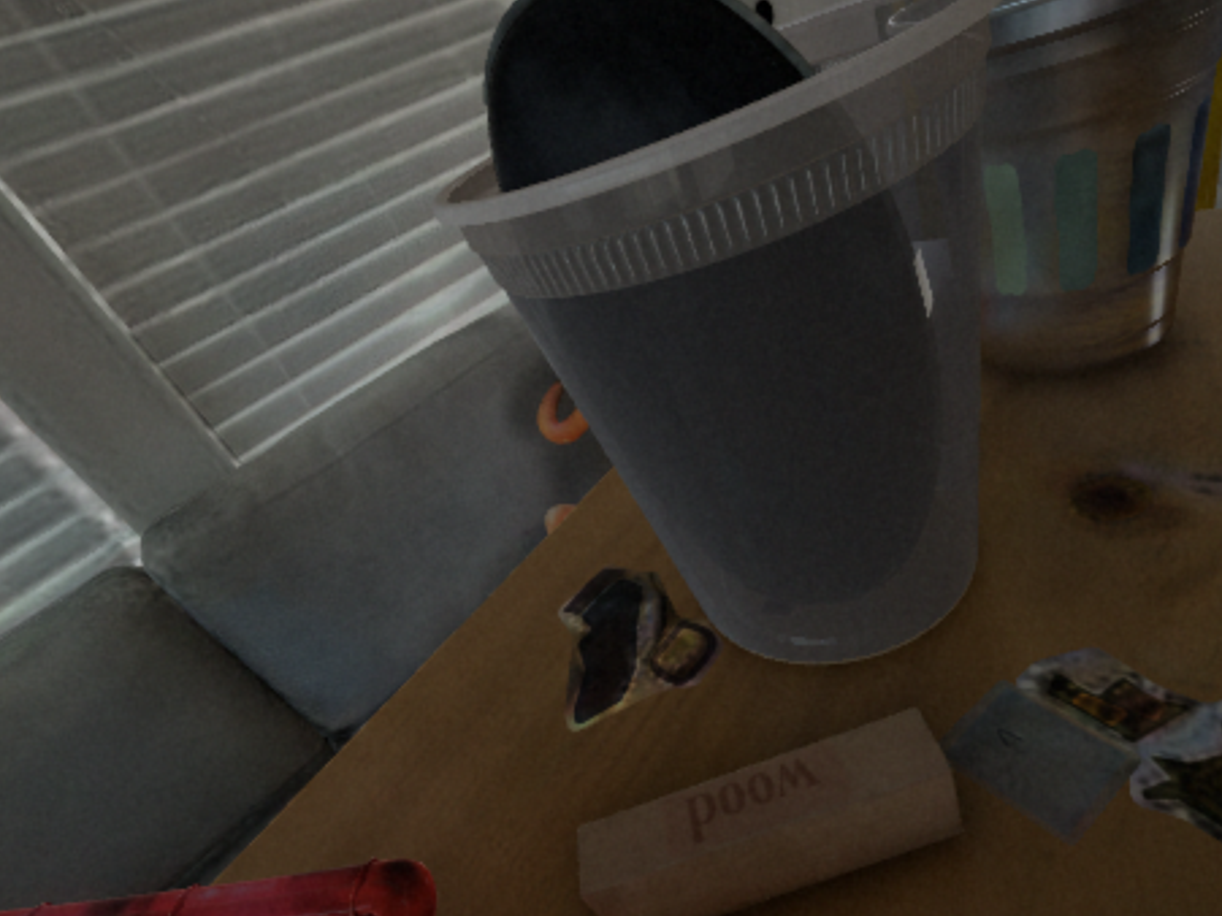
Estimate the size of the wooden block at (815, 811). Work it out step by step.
Actual size ≈ 7.5 cm
Edges: (580, 893), (950, 765)
Size in pixels = √((950 − 580)² + (893 − 765)²) = 392 px
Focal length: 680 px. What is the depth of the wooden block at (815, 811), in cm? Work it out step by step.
Distance from the camera = focal length × actual size / size in pixels = 680 × 7.5 / 392 = 13.0 cm
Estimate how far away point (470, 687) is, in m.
0.227
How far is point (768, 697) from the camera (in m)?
0.183
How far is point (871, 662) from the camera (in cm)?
18.0
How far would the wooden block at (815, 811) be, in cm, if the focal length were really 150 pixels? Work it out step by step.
Distance from the camera = focal length × actual size / size in pixels = 150 × 7.5 / 392 = 2.9 cm
